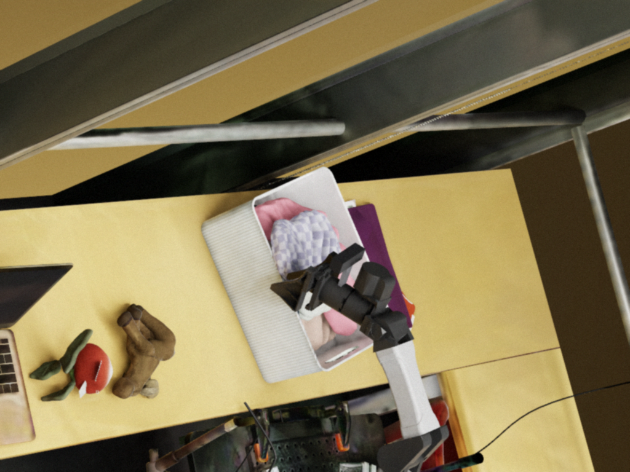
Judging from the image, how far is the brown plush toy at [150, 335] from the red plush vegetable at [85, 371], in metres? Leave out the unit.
0.22

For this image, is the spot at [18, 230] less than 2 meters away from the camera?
No

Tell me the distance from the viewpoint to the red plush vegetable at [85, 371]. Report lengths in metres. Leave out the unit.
4.21

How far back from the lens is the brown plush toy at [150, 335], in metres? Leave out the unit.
4.39

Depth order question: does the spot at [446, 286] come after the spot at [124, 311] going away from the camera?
Yes

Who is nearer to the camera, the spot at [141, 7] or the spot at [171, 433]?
spot at [141, 7]

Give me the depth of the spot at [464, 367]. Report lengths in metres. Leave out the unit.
5.21

